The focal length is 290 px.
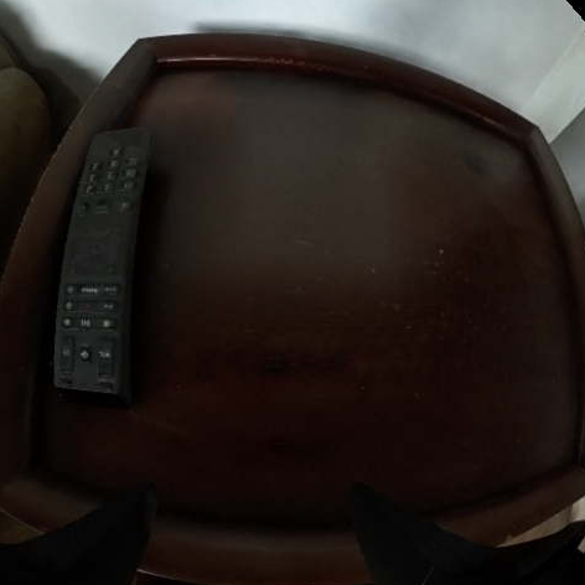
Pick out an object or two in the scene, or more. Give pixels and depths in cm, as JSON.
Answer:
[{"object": "black slim remote control", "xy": [83, 284], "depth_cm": 13.0}]

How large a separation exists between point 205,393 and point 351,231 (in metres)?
0.132

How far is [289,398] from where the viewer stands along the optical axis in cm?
15.1

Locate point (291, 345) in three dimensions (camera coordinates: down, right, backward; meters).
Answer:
(0.029, 0.000, -0.160)

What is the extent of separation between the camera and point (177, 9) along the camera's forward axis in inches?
9.34

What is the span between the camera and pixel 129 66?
0.187m

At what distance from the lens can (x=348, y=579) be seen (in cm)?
10.1

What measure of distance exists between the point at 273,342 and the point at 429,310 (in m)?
0.103

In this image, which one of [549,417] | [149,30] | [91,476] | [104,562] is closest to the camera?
[104,562]

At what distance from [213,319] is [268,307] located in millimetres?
31

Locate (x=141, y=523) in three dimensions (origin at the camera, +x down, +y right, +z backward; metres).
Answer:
(0.073, -0.044, -0.063)

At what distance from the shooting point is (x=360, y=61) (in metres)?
0.230

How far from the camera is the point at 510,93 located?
321 millimetres

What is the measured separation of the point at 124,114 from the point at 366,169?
0.202 metres

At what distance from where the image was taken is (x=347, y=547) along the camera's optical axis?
0.375 ft

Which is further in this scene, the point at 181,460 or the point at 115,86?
the point at 115,86

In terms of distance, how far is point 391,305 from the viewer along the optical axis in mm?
175

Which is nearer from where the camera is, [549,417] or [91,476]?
[91,476]
